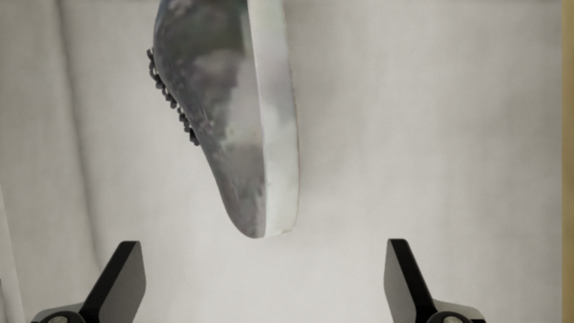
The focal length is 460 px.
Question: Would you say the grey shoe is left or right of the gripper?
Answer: left

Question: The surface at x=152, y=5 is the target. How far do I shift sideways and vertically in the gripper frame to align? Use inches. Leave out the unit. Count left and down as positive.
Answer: (+3.2, -2.8)

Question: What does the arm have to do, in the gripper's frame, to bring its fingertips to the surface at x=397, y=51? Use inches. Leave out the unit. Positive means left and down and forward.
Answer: (-3.2, -1.7, +6.5)

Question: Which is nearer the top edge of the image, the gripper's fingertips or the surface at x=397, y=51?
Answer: the surface at x=397, y=51

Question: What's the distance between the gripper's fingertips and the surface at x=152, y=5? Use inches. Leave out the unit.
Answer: 8.0

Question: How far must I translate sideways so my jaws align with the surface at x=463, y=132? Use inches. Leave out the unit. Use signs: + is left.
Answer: -5.1

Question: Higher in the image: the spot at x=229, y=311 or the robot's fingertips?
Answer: the robot's fingertips

